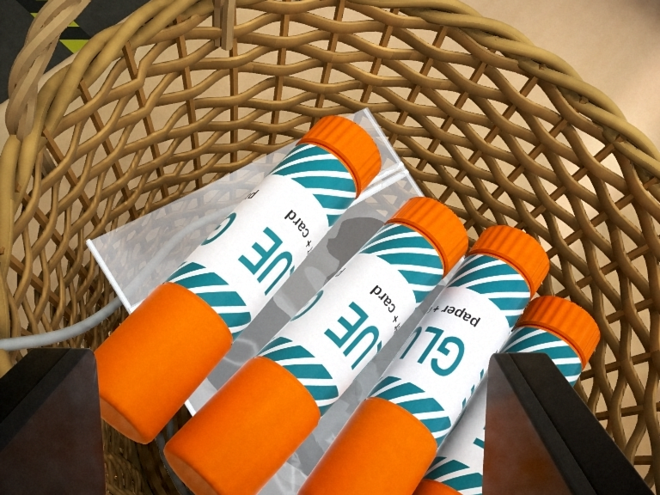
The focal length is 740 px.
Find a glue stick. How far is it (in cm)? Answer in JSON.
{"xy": [461, 347], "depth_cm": 16.2}
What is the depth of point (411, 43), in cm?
19.9
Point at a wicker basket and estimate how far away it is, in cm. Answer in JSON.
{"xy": [34, 119], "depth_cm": 15.2}
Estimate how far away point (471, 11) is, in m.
0.191
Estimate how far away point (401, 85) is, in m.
0.211
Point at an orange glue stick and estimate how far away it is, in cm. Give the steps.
Position in the image: (337, 160)
Endpoints: (248, 194), (312, 249)
Span in the image = sqrt((312 - 248)^2 + (249 - 194)^2) = 84 px
Actual span: about 1.8 cm
Depth = focal length * actual span / span in the image = 740 * 1.8 / 84 = 15.9 cm
